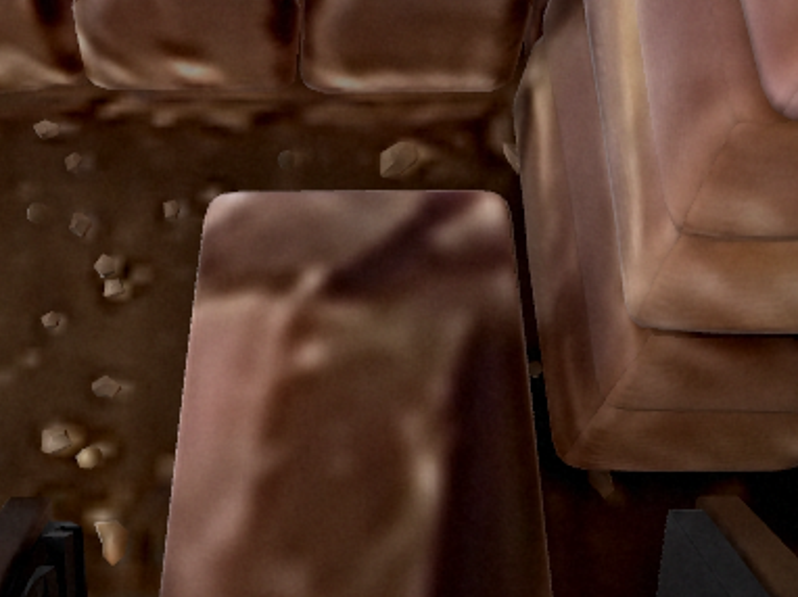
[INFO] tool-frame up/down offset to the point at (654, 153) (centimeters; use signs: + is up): 4.0
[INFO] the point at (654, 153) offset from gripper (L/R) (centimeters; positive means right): 2.5
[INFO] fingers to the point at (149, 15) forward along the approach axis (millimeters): 55
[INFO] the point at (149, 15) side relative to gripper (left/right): left
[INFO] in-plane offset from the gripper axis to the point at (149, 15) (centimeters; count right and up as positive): (-2.7, 5.2)
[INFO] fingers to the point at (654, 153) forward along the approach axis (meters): 0.008
